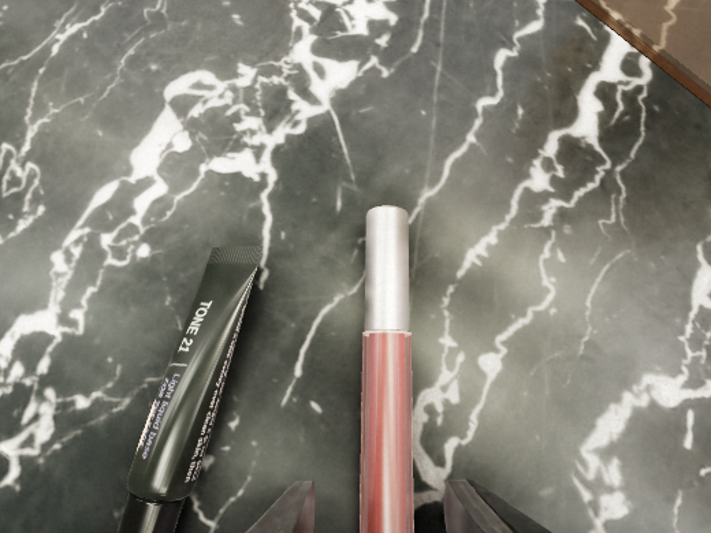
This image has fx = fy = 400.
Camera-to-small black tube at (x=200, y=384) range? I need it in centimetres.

Around 11.2 cm

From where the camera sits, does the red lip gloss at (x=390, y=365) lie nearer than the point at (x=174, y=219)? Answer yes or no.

Yes

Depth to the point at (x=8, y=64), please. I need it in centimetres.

Around 16.3 cm

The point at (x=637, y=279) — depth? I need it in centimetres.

Around 13.6 cm

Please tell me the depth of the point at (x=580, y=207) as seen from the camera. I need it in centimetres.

Around 14.3 cm

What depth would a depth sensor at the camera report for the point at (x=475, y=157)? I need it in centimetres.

Around 14.9 cm

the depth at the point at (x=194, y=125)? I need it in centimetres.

Around 15.4 cm

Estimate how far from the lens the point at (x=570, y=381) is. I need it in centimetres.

Around 12.7 cm

